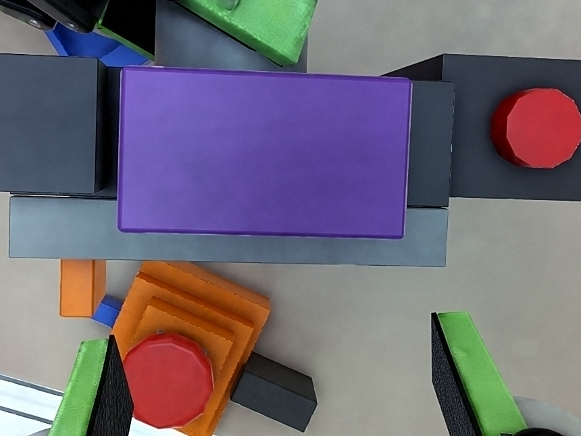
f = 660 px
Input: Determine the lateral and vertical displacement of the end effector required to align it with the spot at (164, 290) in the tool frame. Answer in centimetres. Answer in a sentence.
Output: To line the gripper up with the spot at (164, 290) in its own frame, it should move 6.4 centimeters to the left and 13.7 centimeters down.
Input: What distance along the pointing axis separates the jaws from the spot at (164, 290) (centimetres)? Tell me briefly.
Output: The spot at (164, 290): 22.5 centimeters.
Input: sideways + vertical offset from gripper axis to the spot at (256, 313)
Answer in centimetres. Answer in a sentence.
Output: To center the spot at (256, 313) on the tool axis, the gripper moves 0.4 centimeters to the left and 15.9 centimeters down.
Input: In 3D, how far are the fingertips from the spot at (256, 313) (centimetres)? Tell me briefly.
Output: About 28.3 centimeters straight-line.
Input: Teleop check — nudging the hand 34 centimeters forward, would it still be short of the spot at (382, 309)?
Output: No
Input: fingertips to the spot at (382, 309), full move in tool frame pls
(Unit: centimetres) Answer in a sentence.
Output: It's 8.5 centimeters to the right, 17.3 centimeters down and 26.0 centimeters forward in the gripper's frame.
